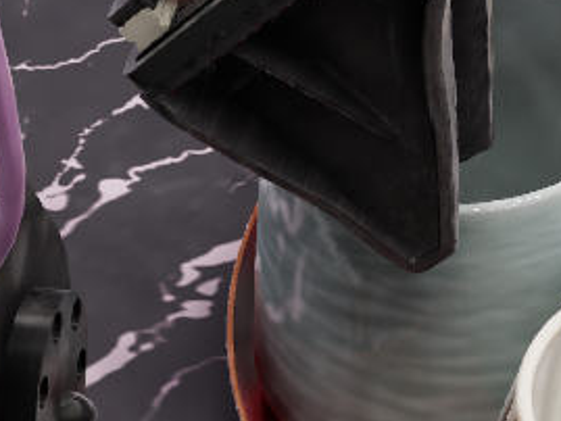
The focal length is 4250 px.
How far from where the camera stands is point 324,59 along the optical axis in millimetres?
894

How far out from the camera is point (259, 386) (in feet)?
3.361

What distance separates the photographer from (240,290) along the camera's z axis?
1023mm

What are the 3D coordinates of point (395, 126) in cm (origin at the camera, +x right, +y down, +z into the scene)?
(2.4, -1.8, 90.2)

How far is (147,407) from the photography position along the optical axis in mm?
1031

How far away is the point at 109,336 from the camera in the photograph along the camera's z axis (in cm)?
105.2

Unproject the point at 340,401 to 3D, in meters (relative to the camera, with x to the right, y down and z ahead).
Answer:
(0.014, 0.044, 0.983)

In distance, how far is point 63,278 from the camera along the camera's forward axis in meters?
0.873

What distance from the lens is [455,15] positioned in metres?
0.937

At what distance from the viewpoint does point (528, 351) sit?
916 millimetres

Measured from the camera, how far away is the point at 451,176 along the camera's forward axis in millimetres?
905

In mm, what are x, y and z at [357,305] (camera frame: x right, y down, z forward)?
(17, 21, 963)
